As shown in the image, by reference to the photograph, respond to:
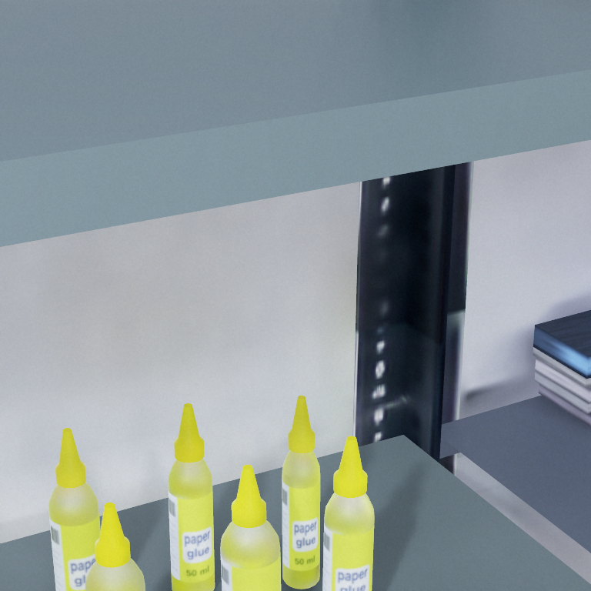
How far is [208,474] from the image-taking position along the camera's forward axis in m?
0.927

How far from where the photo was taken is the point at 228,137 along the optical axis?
1.777ft

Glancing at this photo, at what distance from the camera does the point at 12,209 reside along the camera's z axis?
51.2 cm

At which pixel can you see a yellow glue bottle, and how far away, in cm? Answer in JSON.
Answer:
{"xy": [195, 552], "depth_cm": 93.7}

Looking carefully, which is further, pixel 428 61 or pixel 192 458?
pixel 192 458

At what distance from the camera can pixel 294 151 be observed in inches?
21.94

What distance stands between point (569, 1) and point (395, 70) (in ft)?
0.495

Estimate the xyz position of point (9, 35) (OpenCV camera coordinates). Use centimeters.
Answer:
(-12.3, -11.2, 65.7)

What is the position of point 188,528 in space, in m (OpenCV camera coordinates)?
(-0.065, 0.142, 0.930)

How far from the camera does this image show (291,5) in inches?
28.00

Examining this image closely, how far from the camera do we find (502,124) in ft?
1.965

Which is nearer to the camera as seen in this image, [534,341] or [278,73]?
[278,73]

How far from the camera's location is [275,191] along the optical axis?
1.836 feet

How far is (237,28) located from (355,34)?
0.052 meters

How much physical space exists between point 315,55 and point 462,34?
75 millimetres

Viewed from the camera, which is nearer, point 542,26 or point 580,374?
point 542,26

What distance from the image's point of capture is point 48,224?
52.0 cm

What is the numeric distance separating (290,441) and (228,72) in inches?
14.62
